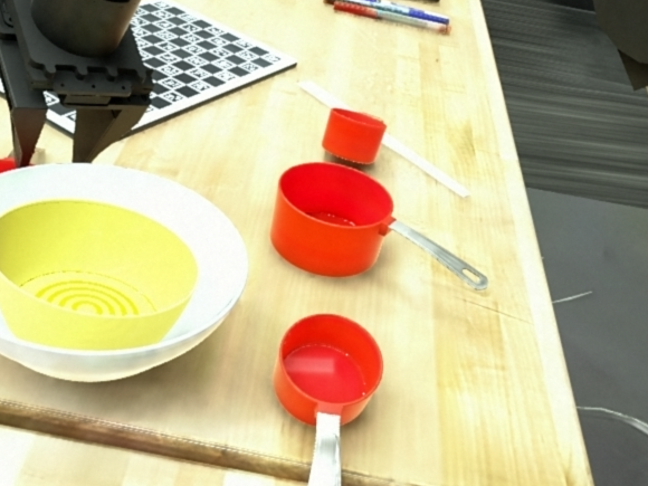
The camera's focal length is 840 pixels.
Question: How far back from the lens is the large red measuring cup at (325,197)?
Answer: 0.672 m

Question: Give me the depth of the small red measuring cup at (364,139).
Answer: 0.733 m

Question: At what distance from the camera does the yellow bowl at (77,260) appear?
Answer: 0.520 m

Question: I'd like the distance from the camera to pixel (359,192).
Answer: 0.663 m

